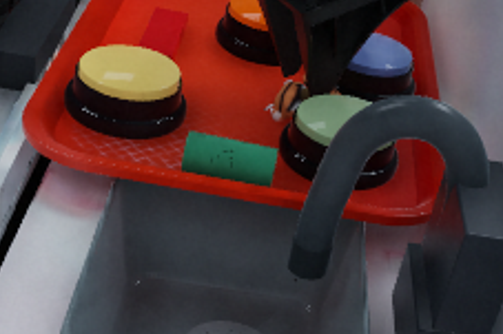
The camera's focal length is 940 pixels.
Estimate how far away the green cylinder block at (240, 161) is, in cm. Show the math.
True size: about 5.9 cm
Endpoints: (184, 150), (274, 168)
Size in pixels = sqrt((274 - 184)^2 + (168 - 150)^2) = 92 px
Distance = focal length * true size / size in pixels = 940 * 5.9 / 92 = 60.3 cm
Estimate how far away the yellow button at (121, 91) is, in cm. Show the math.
True size: about 8.2 cm
Endpoints: (64, 91), (181, 91)
Size in pixels = 181 - 64 = 117 px
Distance = focal length * true size / size in pixels = 940 * 8.2 / 117 = 65.9 cm
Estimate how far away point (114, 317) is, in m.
0.617
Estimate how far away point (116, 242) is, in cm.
61.7
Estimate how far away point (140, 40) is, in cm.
74.8
